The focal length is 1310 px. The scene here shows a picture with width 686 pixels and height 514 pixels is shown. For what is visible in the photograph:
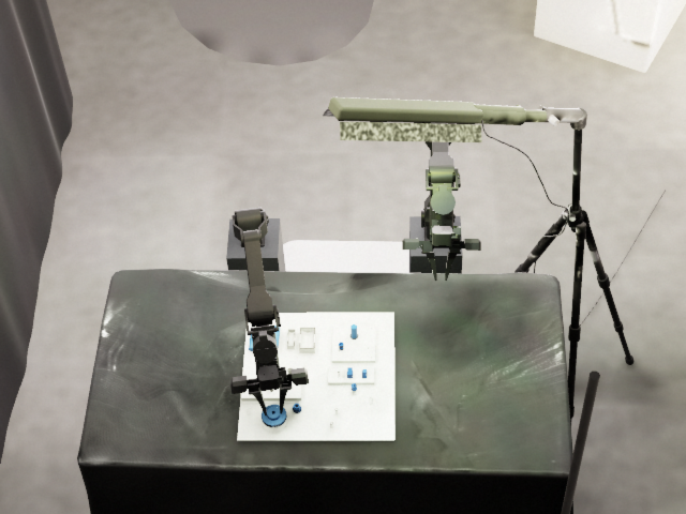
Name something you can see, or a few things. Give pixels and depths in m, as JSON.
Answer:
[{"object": "light stand", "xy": [583, 230], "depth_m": 3.398}]

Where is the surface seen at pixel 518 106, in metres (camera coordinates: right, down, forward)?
(0.395, -0.340, 2.959)

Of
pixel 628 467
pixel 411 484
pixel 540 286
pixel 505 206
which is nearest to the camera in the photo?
pixel 411 484

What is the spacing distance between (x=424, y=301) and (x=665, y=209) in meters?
1.483

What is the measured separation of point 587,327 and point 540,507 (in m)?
1.164

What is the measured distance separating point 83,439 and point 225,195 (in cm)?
163.4

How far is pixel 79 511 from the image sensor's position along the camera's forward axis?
3.931 meters

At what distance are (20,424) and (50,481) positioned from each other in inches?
9.35

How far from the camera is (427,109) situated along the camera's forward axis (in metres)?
2.815

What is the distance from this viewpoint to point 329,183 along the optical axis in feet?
15.460

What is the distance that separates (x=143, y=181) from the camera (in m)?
4.750

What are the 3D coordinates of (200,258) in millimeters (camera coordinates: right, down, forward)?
(-489, 6, 4518)

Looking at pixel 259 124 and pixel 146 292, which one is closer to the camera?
pixel 146 292

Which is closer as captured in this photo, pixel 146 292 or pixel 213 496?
pixel 213 496

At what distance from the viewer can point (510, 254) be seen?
4484mm

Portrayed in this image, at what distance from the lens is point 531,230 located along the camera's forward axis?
4545mm

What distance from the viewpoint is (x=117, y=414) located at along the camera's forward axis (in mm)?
3263

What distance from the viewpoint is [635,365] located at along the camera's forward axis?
4.186 meters
